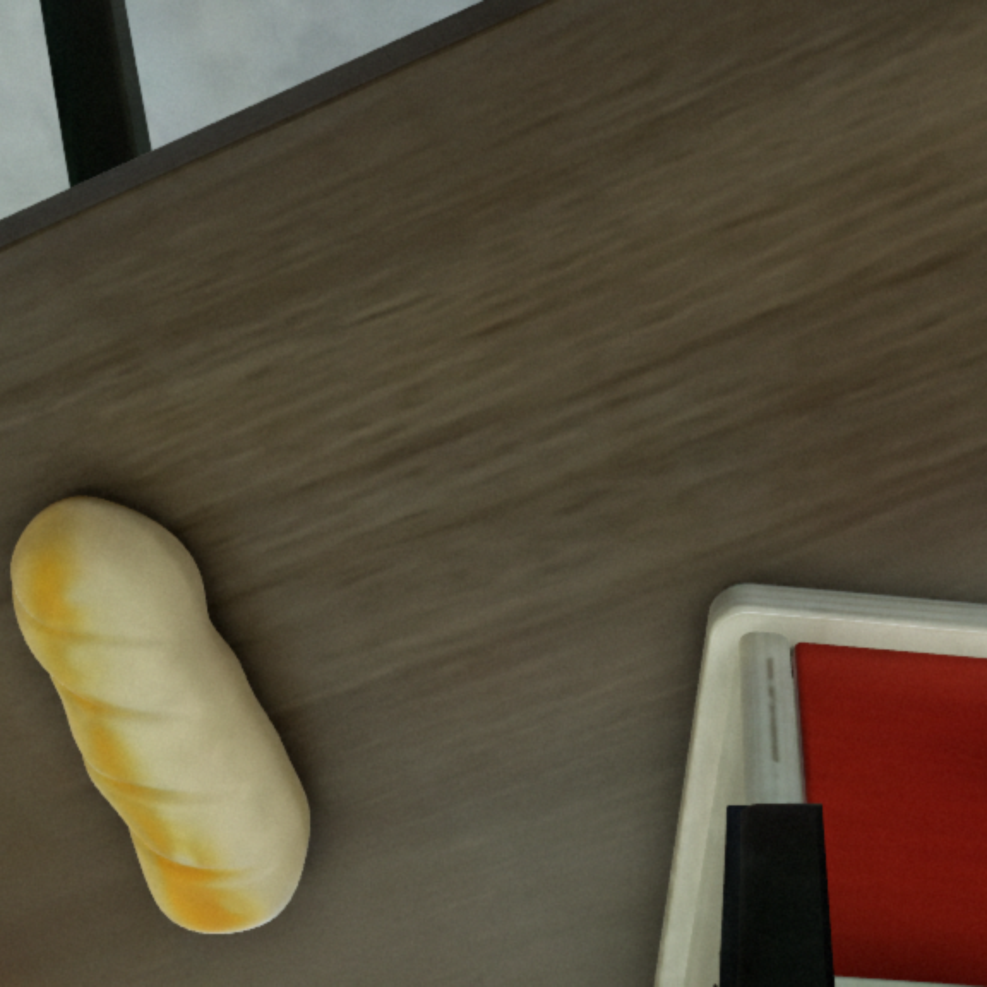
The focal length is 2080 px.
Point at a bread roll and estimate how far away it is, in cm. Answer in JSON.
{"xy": [89, 580], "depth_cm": 35.9}
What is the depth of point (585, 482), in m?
0.38
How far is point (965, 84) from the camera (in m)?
0.34
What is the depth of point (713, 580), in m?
0.39
